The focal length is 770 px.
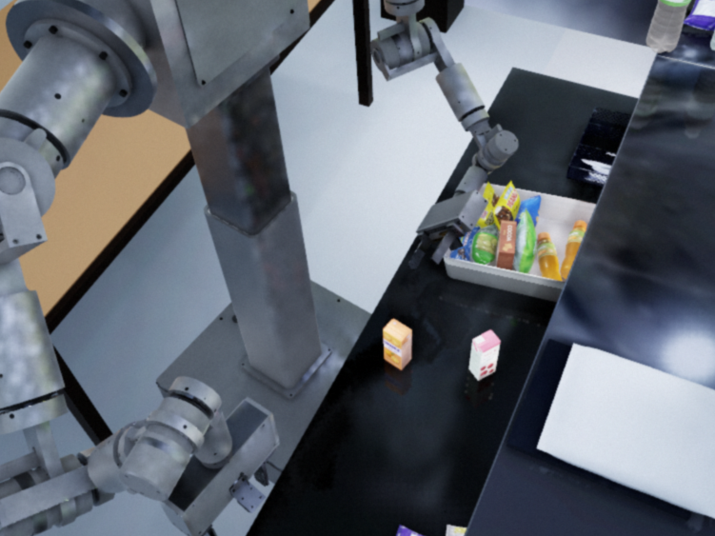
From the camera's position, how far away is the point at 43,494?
0.969m

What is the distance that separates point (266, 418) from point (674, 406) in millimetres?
588

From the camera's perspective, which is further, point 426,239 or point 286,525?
point 426,239

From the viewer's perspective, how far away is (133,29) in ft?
3.591

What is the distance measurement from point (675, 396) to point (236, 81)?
84.7 centimetres

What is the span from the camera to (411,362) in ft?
5.606

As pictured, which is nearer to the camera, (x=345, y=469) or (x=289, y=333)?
(x=345, y=469)

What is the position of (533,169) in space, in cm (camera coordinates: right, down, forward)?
(46.9, -26.1, 205.3)

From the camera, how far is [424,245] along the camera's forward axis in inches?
67.75

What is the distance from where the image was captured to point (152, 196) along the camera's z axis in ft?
6.881

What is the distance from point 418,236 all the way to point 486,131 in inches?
11.27

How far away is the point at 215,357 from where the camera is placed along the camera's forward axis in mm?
2159

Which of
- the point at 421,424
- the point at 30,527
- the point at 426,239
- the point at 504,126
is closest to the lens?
the point at 30,527

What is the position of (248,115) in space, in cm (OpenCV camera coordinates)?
(-19.5, -27.4, 138.7)

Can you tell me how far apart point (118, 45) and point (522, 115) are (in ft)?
4.610

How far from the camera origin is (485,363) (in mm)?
1623

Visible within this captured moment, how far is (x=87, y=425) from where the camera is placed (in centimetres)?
223.6
